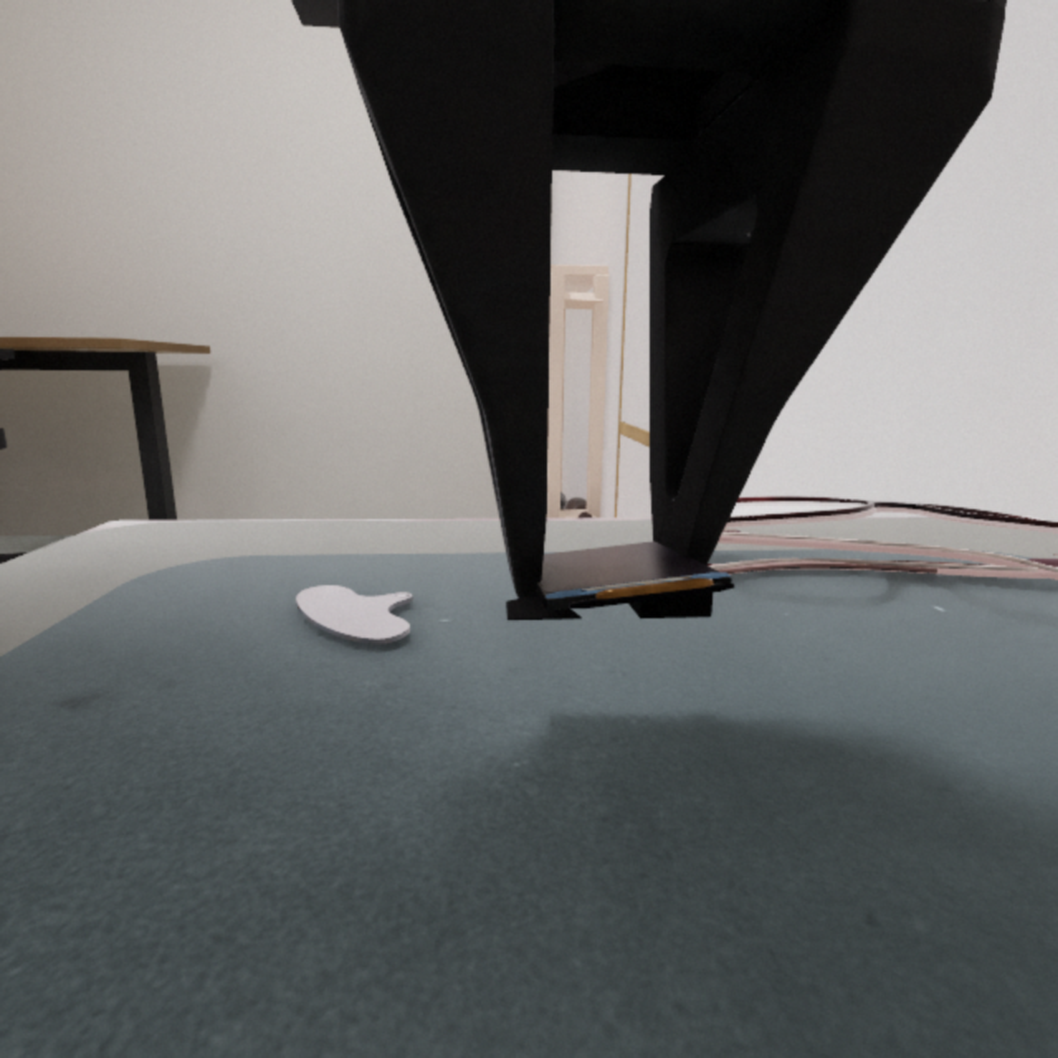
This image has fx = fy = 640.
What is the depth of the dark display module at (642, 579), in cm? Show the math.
Real span ≈ 2.9 cm
Opposite edges: (540, 581), (732, 578)
Apparent span = √((732 - 540)² + (581 - 578)²) = 192 px
Depth = focal length · real span / apparent span = 640 · 2.9 / 192 = 9.7 cm
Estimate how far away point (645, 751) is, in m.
0.10
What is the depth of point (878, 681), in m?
0.13
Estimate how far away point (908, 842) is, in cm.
8.4
